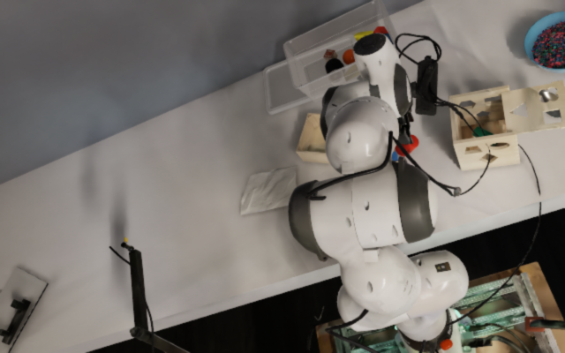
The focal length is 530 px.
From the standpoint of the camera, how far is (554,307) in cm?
126.0

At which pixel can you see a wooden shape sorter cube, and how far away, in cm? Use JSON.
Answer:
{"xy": [468, 153], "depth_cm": 129.8}

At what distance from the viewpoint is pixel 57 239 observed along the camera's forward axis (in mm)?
1883

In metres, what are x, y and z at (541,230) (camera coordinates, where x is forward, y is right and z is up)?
(2.248, 1.089, -0.228)

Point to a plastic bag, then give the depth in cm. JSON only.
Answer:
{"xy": [258, 191], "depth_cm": 160.8}

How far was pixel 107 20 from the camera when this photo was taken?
61.96 inches

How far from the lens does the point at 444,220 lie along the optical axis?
1337 millimetres

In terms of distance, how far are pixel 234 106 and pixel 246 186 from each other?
33.3 cm

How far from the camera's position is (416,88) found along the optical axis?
1.205 metres

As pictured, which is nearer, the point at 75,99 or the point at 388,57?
the point at 388,57

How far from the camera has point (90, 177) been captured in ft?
6.429

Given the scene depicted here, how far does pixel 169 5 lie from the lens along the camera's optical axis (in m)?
1.561

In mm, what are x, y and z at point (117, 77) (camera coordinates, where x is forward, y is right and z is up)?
(1768, -545, 329)

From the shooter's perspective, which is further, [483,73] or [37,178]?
[37,178]

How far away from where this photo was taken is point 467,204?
4.365 ft

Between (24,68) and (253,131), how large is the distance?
746 mm

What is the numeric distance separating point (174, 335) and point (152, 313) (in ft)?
4.156

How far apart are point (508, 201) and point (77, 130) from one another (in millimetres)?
1479

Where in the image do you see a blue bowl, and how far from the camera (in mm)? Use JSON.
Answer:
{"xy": [538, 28], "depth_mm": 1407}

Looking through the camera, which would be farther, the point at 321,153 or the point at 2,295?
the point at 2,295
